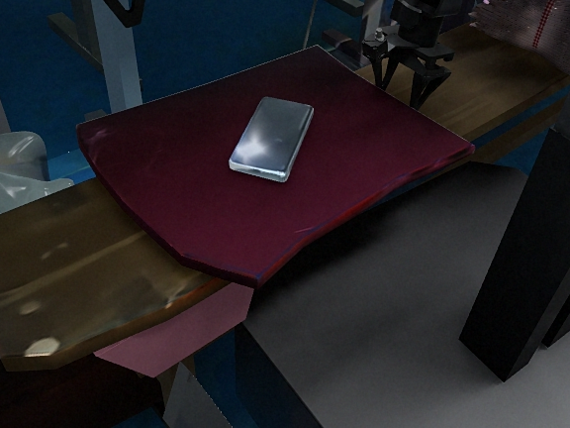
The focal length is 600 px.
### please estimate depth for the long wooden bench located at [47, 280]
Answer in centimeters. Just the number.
63.4

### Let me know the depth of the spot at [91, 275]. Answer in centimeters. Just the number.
64.1

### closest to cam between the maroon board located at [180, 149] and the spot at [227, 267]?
spot at [227, 267]

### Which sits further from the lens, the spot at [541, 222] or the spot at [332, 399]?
spot at [332, 399]

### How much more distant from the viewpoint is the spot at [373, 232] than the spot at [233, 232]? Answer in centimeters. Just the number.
27.5

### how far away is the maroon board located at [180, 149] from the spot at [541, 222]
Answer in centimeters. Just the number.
43.9

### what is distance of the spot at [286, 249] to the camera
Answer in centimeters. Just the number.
65.2

